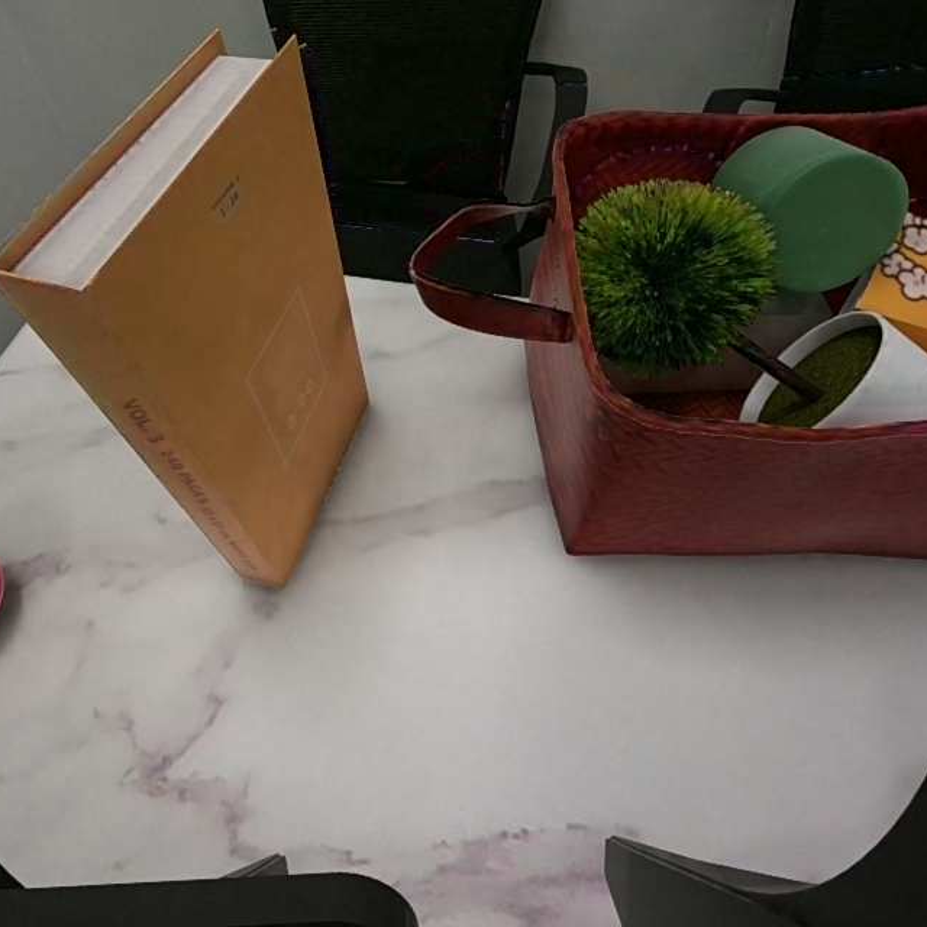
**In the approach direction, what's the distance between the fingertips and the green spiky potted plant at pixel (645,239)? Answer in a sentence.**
In the pointing direction, the distance still to close between the jaws and the green spiky potted plant at pixel (645,239) is 231 millimeters.

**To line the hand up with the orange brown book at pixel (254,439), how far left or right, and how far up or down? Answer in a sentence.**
Getting the TCP in line with the orange brown book takes 89 millimeters left and 55 millimeters up.

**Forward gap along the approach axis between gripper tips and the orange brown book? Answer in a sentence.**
In the gripper's forward direction, the gap from the tips to the orange brown book measures 193 millimeters.

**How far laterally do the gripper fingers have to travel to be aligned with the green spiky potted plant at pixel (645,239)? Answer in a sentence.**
For the fingers to line up with the green spiky potted plant at pixel (645,239), the hand should shift 119 millimeters right.

